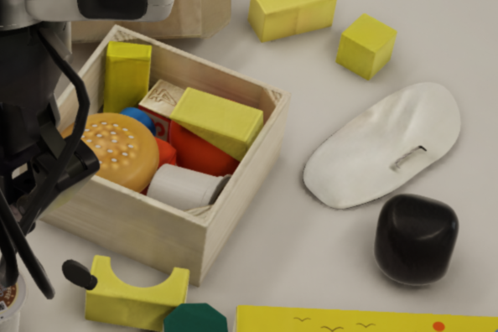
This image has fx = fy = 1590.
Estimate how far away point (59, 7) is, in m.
0.72
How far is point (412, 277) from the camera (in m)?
1.01
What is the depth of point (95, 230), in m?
1.02
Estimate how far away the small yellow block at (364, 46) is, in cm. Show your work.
True size ≈ 4.1 cm
Opposite edges: (351, 71), (379, 21)
Apparent size = sqrt((379 - 351)^2 + (71 - 21)^2) = 57 px
Distance = focal length * true size / apparent size = 1590 * 4.1 / 57 = 114.4 cm
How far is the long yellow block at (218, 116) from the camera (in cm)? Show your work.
True size ≈ 3.2 cm
Opposite edges: (205, 139), (229, 99)
Apparent size = sqrt((229 - 205)^2 + (139 - 99)^2) = 47 px
Distance = focal length * true size / apparent size = 1590 * 3.2 / 47 = 108.3 cm
